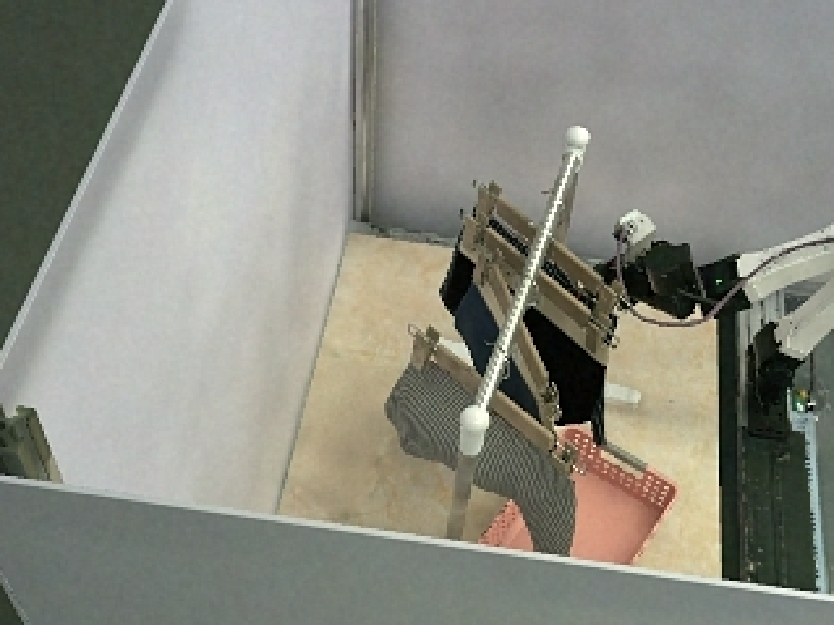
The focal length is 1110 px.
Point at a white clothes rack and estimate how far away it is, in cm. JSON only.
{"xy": [466, 466], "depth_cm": 123.7}
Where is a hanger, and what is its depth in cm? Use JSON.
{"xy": [563, 464], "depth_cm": 126.6}
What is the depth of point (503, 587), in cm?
64.2
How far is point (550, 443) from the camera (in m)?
1.284
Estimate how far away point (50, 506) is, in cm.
61.5
